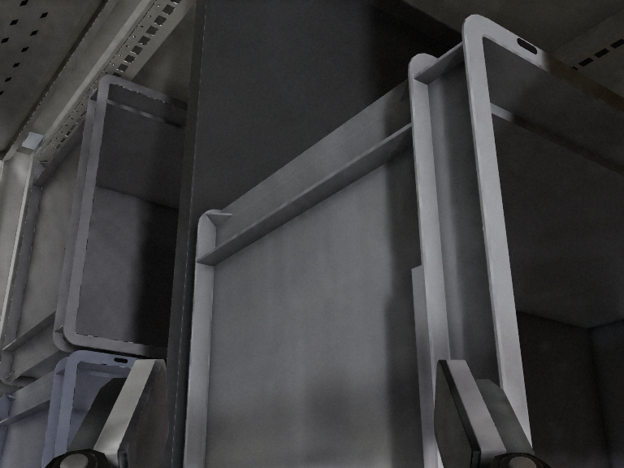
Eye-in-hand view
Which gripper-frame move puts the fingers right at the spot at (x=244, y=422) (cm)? left 4.6 cm, down 20.3 cm and forward 27.2 cm
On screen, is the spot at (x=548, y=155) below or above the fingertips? above
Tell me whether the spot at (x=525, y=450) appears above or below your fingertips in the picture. below
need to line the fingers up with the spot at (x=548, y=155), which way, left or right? right
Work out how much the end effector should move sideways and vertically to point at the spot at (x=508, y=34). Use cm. right 11.4 cm and up 6.4 cm
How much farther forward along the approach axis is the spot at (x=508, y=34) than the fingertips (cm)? 26.4 cm
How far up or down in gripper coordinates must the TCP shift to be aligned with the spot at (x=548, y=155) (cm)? down 2.5 cm
